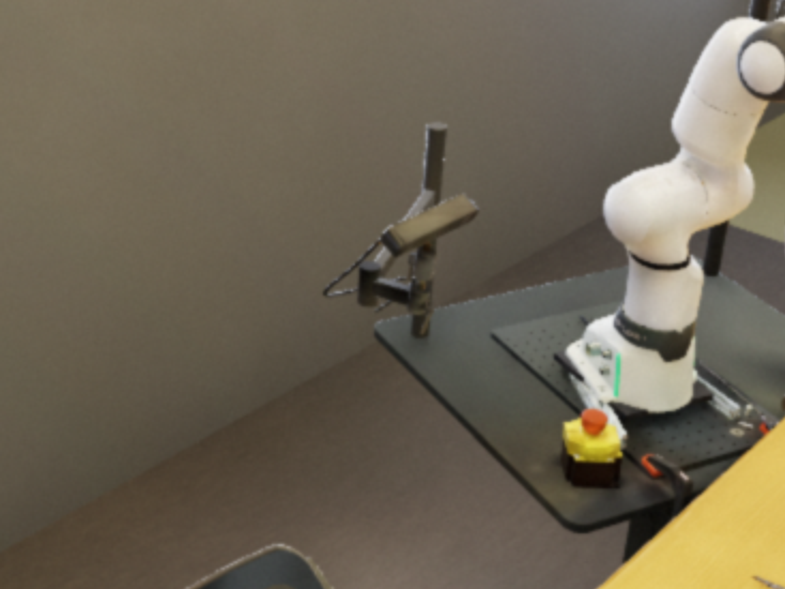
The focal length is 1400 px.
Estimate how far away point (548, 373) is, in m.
2.333
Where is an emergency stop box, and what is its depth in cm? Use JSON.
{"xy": [582, 442], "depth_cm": 205.3}
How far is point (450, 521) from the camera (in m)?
3.449
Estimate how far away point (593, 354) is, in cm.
224.3
